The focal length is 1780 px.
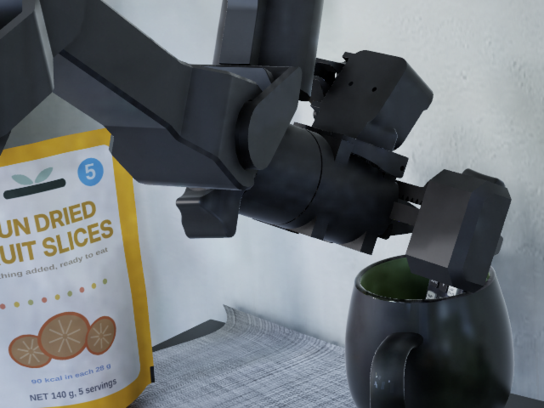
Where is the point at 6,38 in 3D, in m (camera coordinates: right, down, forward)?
(-0.102, -0.063, 0.683)

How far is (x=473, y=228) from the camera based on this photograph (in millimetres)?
977

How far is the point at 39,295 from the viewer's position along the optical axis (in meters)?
1.168

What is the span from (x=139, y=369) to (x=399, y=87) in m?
0.318

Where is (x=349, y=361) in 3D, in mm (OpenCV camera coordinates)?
(48, 98, 1108)

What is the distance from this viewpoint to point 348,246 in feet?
3.378

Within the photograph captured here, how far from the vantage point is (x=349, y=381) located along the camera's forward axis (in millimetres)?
1115

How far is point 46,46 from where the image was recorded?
72.2cm

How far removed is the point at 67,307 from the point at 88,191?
7.8 cm

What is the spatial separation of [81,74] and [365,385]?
1.238ft

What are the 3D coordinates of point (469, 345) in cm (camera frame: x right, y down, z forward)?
(11.9, 8.5, 107.4)

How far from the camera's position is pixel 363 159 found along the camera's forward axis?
3.319 ft

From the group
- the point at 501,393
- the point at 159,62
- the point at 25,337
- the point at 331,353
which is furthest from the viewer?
the point at 331,353

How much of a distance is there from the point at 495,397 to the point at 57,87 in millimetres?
403

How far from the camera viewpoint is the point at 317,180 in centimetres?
98.3

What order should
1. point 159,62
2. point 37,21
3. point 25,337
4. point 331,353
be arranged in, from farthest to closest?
point 331,353, point 25,337, point 159,62, point 37,21

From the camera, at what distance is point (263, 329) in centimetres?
132.9

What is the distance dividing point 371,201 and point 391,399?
0.399 feet

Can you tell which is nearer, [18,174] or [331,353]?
[18,174]

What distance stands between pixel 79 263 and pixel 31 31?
1.627ft

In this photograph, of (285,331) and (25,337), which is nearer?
(25,337)

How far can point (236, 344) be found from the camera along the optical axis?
131.7 cm

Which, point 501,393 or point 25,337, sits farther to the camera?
point 25,337
